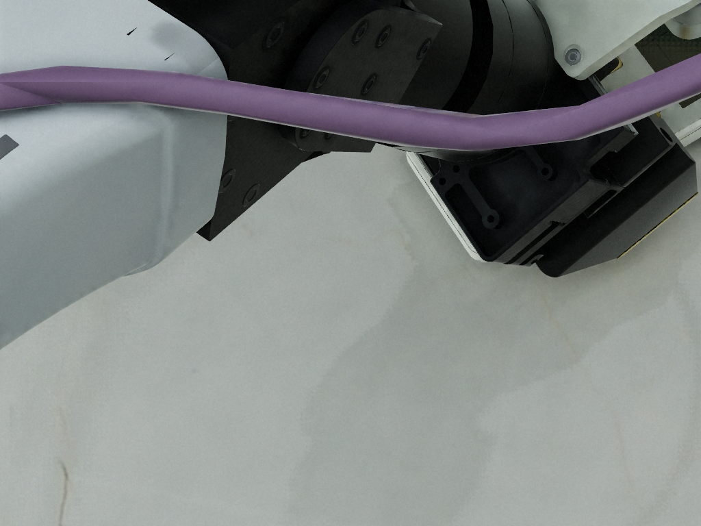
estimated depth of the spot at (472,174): 49.3cm
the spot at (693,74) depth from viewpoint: 29.8cm
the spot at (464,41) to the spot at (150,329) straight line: 19.9cm
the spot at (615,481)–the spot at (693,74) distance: 26.2cm
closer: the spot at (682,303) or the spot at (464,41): The spot at (464,41)
